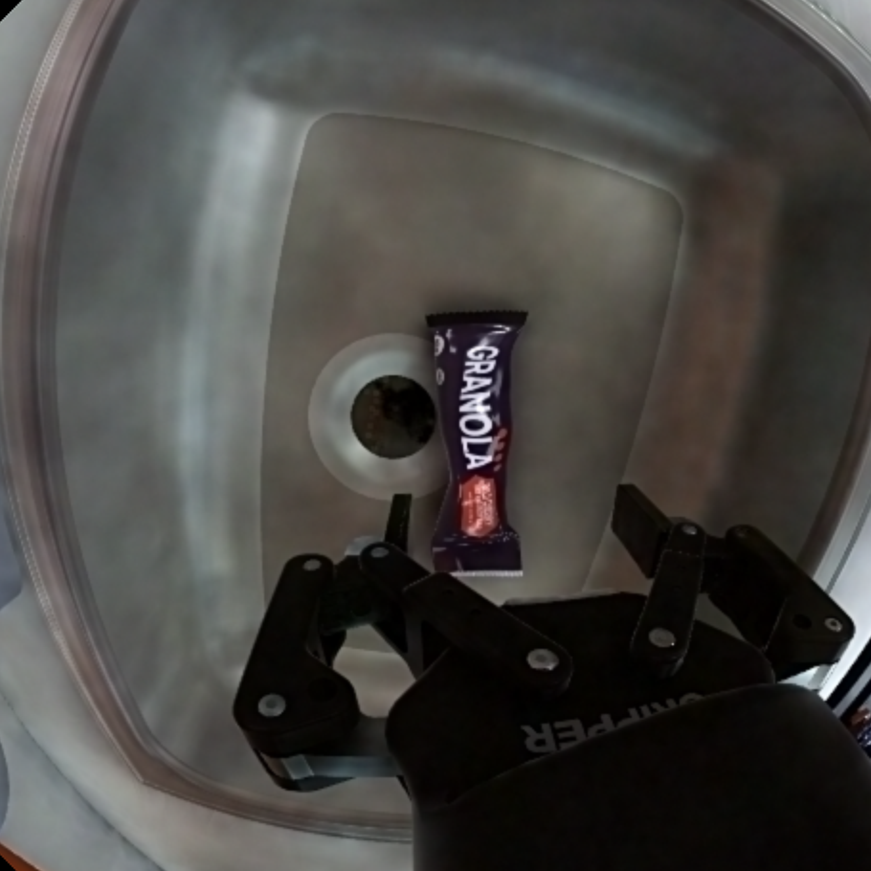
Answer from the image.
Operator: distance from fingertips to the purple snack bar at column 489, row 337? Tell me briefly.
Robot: 7.5 centimeters from the fingertips.
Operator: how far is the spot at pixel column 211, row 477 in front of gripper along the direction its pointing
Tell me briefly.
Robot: Estimated 4.4 centimeters.
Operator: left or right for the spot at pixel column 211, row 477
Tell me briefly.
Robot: Left, judging by the image.
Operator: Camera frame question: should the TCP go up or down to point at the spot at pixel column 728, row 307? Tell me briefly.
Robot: Camera frame says up.
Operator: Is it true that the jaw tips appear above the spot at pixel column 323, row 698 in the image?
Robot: Yes.
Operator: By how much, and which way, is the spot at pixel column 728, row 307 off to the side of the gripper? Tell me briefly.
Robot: Estimate: 13.0 centimeters to the right.
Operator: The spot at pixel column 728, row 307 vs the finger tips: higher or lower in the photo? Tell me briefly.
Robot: In the photo, the spot at pixel column 728, row 307 appears higher than the finger tips.
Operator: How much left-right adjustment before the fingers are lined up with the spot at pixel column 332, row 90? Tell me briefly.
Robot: Roughly 8.3 centimeters to the left.
